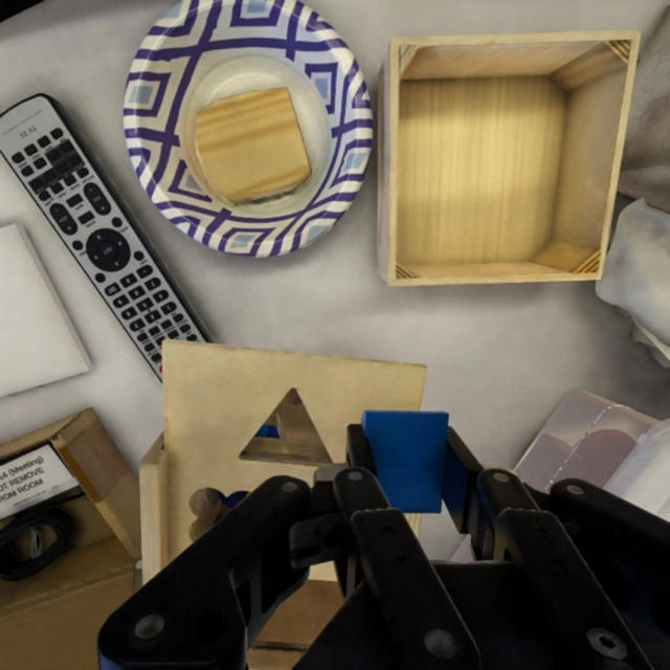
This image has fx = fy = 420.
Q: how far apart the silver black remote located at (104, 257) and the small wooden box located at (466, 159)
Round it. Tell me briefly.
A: Best guess: 26 cm.
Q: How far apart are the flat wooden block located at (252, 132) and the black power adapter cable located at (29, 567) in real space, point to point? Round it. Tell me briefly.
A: 41 cm
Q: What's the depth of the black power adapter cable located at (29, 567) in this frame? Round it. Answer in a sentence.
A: The depth is 37 cm.
